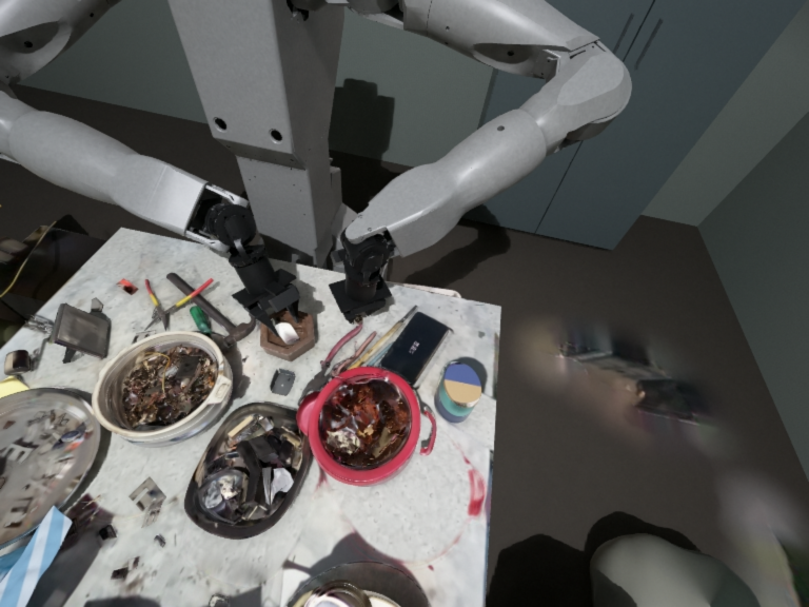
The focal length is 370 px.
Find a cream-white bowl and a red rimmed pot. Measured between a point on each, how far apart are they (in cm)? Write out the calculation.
Cream-white bowl: pixel (106, 413), depth ≈ 56.8 cm
Red rimmed pot: pixel (306, 424), depth ≈ 58.4 cm
Offset in the image plane ≈ 30.6 cm
Depth offset = 58.4 − 56.8 = 1.6 cm
Total distance = √(offset in the image plane² + depth offset²) = √(30.6² + 1.6²) = 30.6 cm
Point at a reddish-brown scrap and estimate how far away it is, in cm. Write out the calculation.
Pixel: (361, 394)
Edges: (334, 394), (392, 453)
Size in the image = √((392 − 334)² + (453 − 394)²) = 83 px
Real size ≈ 13.8 cm
Distance from the camera = focal length × real size / size in the image = 370 × 13.8 / 83 = 61.5 cm
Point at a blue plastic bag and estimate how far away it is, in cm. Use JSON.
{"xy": [19, 572], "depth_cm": 42.6}
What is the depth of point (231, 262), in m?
0.604
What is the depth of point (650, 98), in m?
1.469
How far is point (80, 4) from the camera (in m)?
0.602
